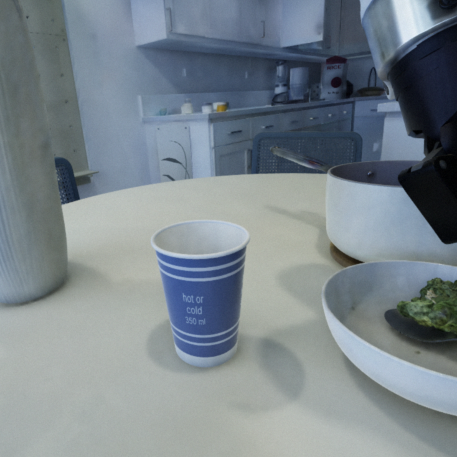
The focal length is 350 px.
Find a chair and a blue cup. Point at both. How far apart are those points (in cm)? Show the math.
Chair: at (263, 135), depth ≈ 157.5 cm
Blue cup: at (198, 261), depth ≈ 26.8 cm
Offset in the image plane ≈ 52.9 cm
Depth offset = 157.5 − 26.8 = 130.7 cm
Distance = √(offset in the image plane² + depth offset²) = √(52.9² + 130.7²) = 141.0 cm
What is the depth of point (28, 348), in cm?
35.3
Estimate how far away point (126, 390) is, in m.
0.292
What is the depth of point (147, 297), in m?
0.436
